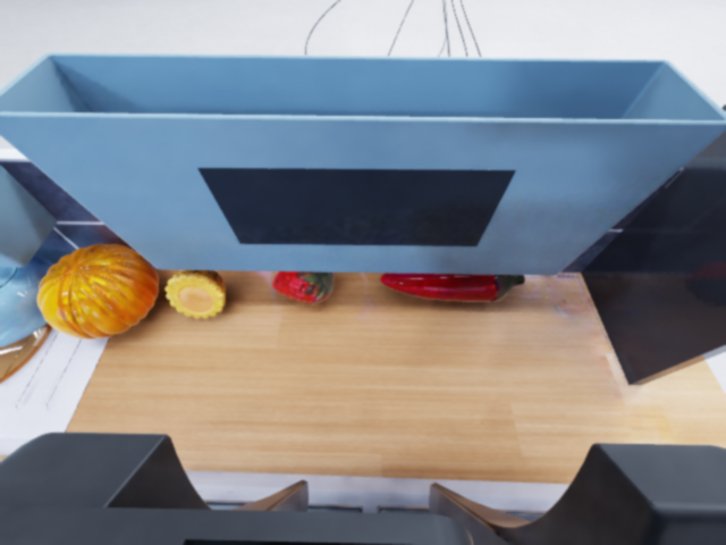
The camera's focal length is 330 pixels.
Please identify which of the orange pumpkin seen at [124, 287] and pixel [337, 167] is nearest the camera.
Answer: pixel [337, 167]
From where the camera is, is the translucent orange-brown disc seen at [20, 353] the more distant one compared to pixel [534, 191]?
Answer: Yes
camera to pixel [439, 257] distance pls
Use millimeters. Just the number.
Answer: 177
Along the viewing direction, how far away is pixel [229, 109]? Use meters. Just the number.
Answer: 0.15
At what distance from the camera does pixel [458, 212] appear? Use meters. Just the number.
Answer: 0.15
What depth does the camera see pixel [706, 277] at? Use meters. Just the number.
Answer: 0.16
